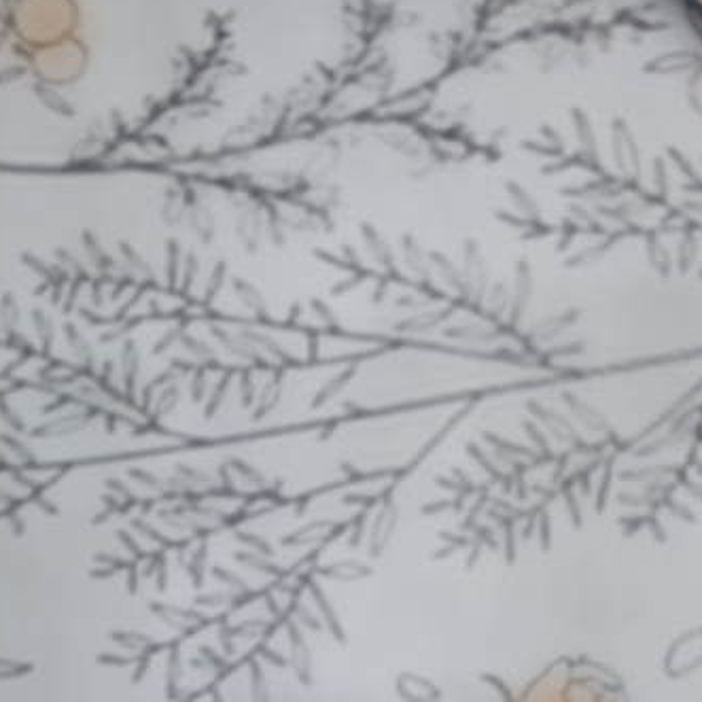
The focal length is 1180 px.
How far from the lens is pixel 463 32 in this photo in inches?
7.58

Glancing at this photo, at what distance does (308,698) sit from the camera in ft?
0.552

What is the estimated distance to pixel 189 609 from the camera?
17.0 cm

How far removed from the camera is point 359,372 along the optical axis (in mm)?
180

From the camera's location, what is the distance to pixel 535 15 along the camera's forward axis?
194 mm

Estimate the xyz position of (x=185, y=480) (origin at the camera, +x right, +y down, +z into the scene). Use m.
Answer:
(-0.025, 0.019, 0.174)

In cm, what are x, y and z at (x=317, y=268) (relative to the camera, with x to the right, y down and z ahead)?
(-0.5, -1.2, 18.2)

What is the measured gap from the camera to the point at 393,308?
0.597 feet

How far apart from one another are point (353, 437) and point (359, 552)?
17mm

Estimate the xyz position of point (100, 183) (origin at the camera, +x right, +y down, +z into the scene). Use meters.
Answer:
(-0.039, -0.026, 0.183)

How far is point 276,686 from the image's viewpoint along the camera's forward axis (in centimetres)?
16.8

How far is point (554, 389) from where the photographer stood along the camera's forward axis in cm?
18.1

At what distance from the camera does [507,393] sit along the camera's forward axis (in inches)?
7.11
